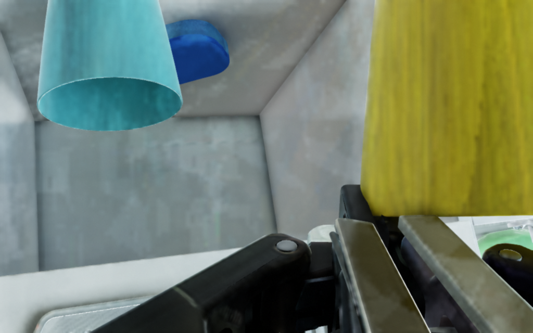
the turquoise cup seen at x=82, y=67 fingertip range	6.1 inches
